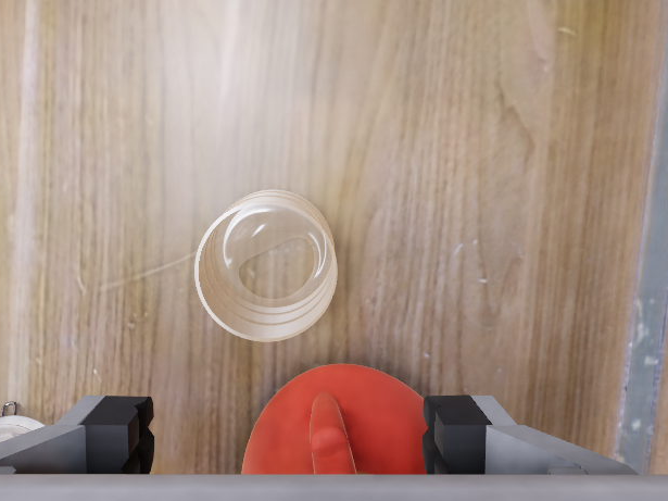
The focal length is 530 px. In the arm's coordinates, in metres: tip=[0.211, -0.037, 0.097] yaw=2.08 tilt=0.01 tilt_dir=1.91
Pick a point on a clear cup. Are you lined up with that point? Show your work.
Clear cup: at (255, 318)
Spot straight below the gripper: (293, 278)
Offset right in the picture ≈ -0.019 m
Offset up in the picture ≈ -0.013 m
Picture right, in the arm's axes = (cos(yaw), sin(yaw)) = (cos(2.08), sin(2.08)) = (-0.487, 0.873)
Picture up, in the arm's axes = (-sin(yaw), cos(yaw)) = (-0.873, -0.487)
Move = offset right × picture right + offset up × picture up = -0.019 × (-0.487, 0.873) + (-0.013) × (-0.873, -0.487) = (0.021, -0.010) m
Goal = tip + move = (0.211, -0.037) + (0.021, -0.010) = (0.232, -0.047) m
Distance to move = √(0.021² + (-0.010)²) = 0.023 m
Lined up (within 0.02 m)? 0.023 ≥ 0.02, so no
